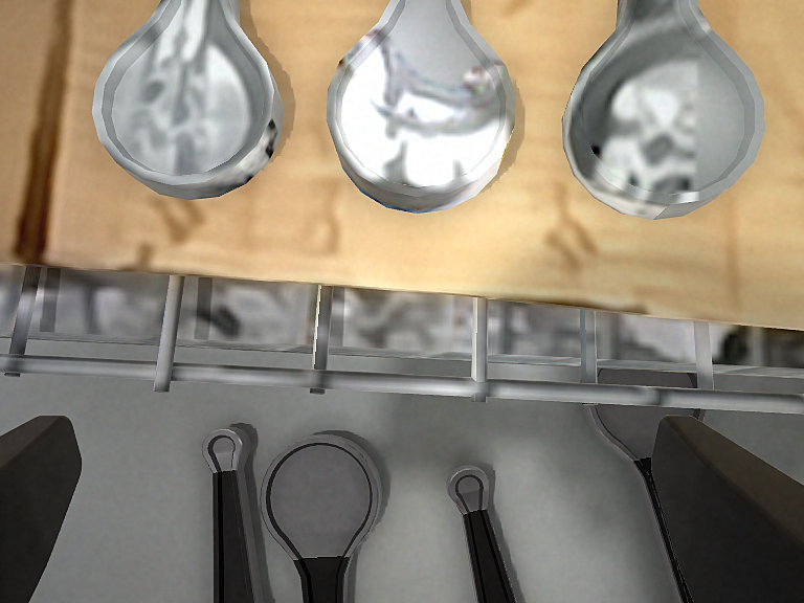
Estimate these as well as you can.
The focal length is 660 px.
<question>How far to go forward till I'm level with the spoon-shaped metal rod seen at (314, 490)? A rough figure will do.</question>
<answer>0.16 metres.</answer>
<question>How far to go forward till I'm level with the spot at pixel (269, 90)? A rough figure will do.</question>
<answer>0.13 metres.</answer>
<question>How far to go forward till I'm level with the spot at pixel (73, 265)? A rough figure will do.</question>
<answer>0.11 metres.</answer>
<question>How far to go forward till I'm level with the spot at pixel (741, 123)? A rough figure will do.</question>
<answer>0.12 metres.</answer>
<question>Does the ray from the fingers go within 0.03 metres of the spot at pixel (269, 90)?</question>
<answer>No.</answer>
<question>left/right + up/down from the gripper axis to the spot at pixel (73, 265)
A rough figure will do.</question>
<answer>0.10 metres left, 0.02 metres down.</answer>
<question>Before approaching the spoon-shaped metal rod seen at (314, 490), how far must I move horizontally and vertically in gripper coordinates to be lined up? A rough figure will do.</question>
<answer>0.04 metres left, 0.15 metres down.</answer>
